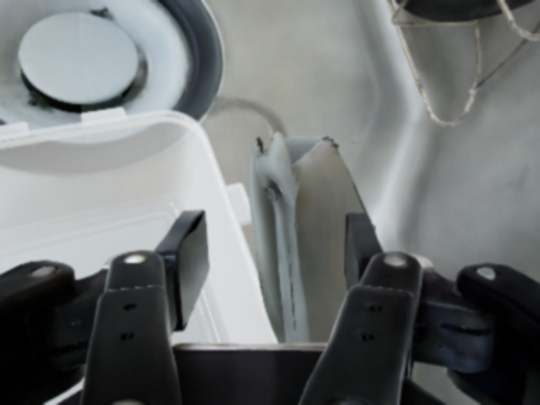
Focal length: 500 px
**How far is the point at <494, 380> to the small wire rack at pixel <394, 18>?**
24.4cm.

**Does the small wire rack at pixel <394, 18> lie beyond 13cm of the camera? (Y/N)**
Y.

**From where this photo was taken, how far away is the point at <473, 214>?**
24.0cm.

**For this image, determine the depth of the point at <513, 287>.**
9.7cm.

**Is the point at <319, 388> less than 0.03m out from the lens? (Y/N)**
N.

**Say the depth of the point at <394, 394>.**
6.2cm.

